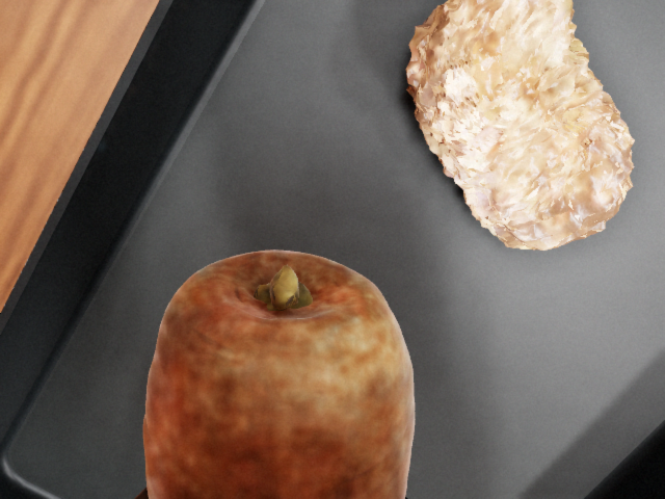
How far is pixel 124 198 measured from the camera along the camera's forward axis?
175mm

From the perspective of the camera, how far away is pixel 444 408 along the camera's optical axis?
20.6 cm

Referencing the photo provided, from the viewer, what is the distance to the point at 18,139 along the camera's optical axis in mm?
185

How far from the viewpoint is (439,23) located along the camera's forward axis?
141 mm

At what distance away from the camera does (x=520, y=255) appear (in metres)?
0.19

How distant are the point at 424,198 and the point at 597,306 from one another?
0.195 ft

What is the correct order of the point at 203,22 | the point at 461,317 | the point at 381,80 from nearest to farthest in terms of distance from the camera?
the point at 203,22
the point at 381,80
the point at 461,317

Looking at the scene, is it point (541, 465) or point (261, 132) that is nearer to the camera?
point (261, 132)

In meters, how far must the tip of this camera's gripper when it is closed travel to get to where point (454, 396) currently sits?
0.12

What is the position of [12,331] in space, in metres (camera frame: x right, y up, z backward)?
(-0.077, -0.020, -0.162)

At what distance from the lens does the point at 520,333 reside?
19.6 centimetres

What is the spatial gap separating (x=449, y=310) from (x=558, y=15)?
8.6 cm

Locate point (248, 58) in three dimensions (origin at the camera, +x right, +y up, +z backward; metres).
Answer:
(-0.021, 0.049, -0.172)

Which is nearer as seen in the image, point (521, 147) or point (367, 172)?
point (521, 147)

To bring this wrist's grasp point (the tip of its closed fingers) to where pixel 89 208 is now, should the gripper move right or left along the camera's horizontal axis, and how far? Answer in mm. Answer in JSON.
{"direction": "left", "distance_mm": 49}

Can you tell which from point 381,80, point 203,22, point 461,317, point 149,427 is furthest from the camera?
point 461,317

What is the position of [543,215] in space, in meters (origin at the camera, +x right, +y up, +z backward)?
(0.051, 0.008, -0.162)

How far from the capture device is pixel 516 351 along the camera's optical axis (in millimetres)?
198

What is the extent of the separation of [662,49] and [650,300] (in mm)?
69

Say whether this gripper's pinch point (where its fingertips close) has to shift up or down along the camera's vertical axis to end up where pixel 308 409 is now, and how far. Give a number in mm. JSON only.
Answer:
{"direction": "up", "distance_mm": 25}

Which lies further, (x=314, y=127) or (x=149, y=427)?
(x=314, y=127)

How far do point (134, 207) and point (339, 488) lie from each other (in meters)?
0.14

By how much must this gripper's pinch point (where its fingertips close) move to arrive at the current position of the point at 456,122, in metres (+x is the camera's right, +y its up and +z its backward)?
(0.034, 0.066, -0.052)

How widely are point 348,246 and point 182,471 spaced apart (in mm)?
131

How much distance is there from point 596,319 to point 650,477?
0.05 m

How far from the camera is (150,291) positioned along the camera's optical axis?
197 mm

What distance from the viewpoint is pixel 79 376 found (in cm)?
21.0
